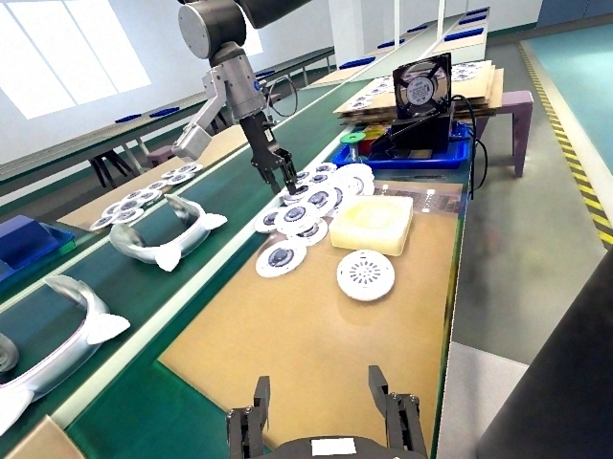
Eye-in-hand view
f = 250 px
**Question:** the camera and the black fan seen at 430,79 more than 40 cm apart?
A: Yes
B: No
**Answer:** A

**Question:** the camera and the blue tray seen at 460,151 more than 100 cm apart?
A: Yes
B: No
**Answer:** B

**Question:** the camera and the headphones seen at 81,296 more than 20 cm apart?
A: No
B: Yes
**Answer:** B

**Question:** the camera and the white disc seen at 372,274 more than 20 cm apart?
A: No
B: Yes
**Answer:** B

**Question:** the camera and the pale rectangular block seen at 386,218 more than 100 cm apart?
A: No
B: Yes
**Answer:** A

